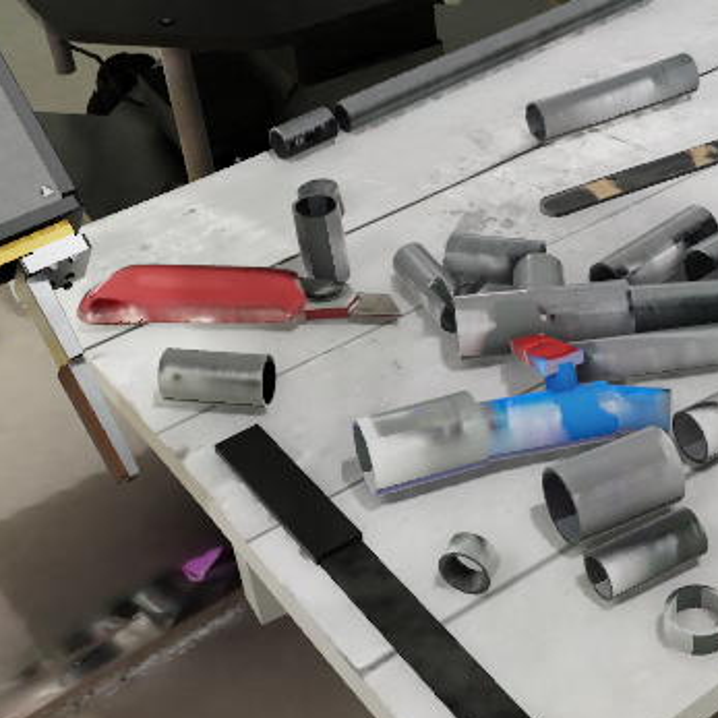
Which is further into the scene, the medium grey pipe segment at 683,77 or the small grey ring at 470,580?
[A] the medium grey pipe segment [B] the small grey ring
A
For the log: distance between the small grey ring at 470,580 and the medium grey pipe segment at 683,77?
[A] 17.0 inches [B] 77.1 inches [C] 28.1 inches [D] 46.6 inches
A
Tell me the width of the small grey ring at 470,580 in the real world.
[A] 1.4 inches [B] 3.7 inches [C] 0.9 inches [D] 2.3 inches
C
